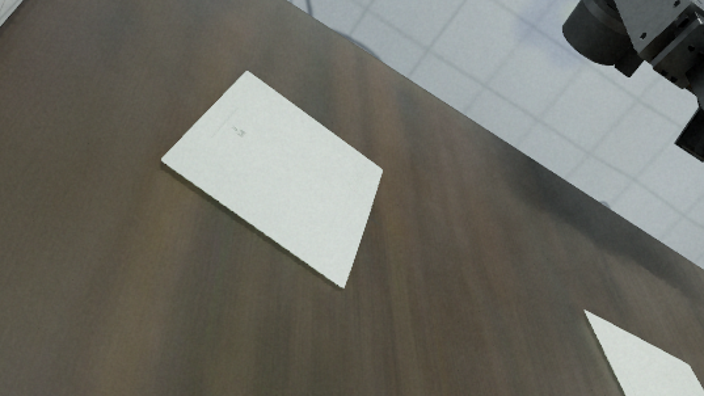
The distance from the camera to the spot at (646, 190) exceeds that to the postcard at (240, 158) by 0.603 m.
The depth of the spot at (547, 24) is 0.913 m.
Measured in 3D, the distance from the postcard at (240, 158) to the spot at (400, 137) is 0.178 m.
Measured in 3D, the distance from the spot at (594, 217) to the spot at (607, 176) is 0.323 m.
